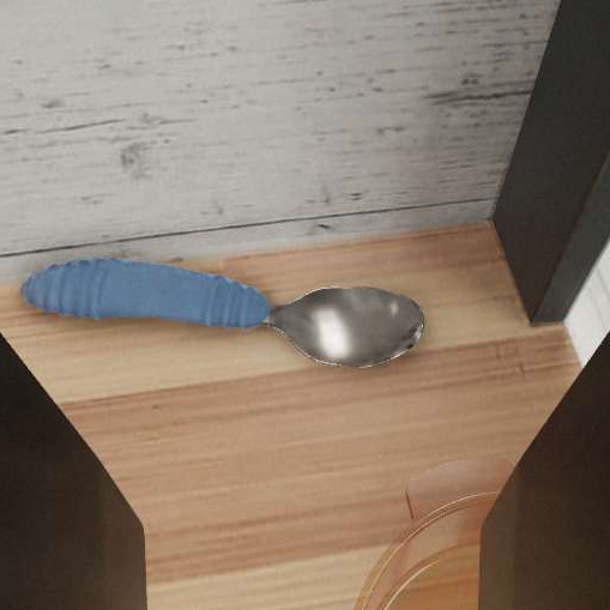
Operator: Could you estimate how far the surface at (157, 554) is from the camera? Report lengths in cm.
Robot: 21.2cm
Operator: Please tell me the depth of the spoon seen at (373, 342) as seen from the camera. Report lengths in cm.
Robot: 24.4cm
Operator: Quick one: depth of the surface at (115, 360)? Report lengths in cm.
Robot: 24.6cm
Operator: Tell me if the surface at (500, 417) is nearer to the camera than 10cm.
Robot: no
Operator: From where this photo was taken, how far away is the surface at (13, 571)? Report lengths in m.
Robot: 0.048m
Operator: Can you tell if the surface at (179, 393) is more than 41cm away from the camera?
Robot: no
